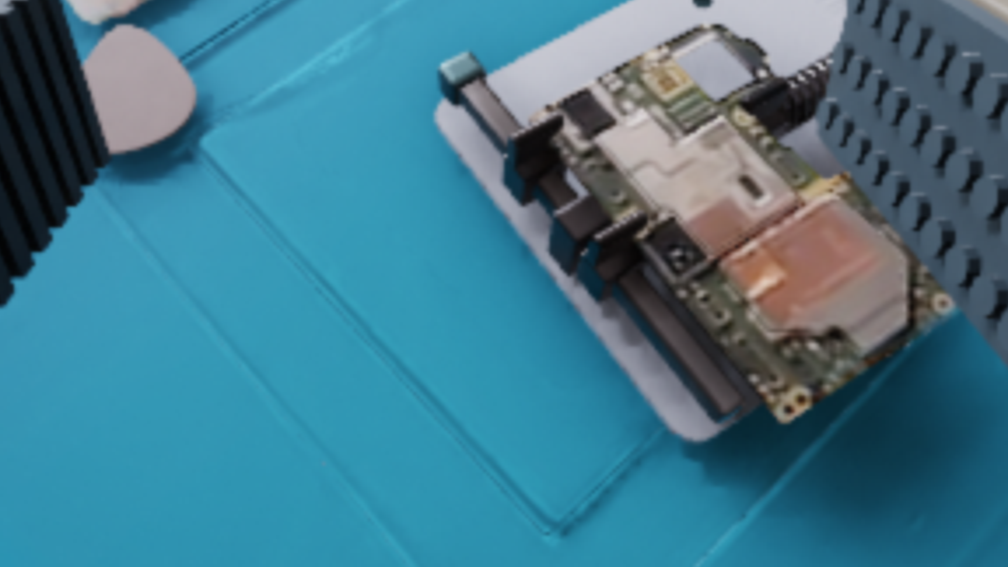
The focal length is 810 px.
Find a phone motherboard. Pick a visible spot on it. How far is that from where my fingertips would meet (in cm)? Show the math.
Where the fingertips would meet: at (455, 15), depth ≈ 9.5 cm
Phone motherboard: at (666, 148), depth ≈ 13.2 cm
Forward = object depth - fingertip depth = 13.2 - 9.5 = 3.7 cm
Right of the fingertips ≈ 3.4 cm
Down from the fingertips ≈ 0.7 cm
Total distance = √(forward² + right² + down²) = √(3.7² + 3.4² + 0.7²) = 5.1 cm
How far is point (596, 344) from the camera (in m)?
0.141
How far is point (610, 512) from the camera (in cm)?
13.1
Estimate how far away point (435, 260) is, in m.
0.148
